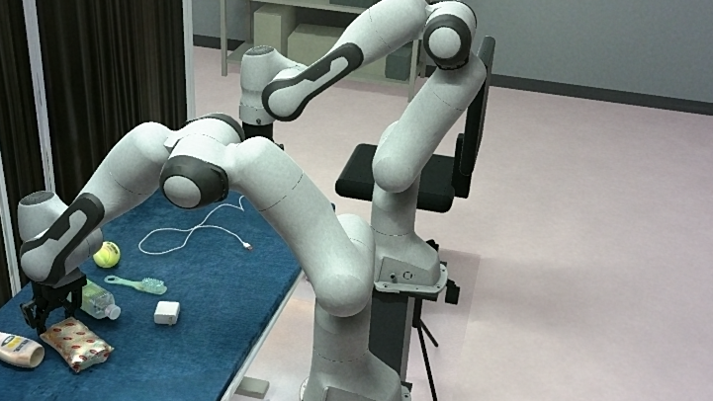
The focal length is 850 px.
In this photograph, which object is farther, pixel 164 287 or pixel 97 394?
pixel 164 287

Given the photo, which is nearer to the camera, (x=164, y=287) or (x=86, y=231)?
(x=86, y=231)

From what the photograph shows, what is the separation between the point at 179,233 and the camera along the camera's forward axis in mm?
2295

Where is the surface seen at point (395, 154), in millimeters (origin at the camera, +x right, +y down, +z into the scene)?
(87, -104, 1913)

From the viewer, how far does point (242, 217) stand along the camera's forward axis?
7.841 ft

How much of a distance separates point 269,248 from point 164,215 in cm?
34.0

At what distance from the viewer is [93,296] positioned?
1927 mm

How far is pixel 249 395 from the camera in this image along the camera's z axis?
2.780 meters

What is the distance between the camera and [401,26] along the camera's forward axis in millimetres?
1836

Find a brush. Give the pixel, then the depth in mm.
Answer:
(146, 283), 2049 mm

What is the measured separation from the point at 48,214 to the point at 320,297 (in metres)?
0.613

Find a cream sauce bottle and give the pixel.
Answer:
[11, 350]

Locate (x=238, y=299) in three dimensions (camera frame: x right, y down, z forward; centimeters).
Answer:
(-28.5, 24.0, 204.4)

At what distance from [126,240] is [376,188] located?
0.698 m

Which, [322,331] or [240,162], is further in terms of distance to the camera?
[322,331]

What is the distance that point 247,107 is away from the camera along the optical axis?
2.009 metres

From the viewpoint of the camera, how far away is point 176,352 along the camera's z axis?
186.0cm

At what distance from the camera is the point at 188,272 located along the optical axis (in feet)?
7.007

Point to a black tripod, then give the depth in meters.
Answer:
(418,306), 2.799 meters

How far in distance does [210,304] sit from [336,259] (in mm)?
630
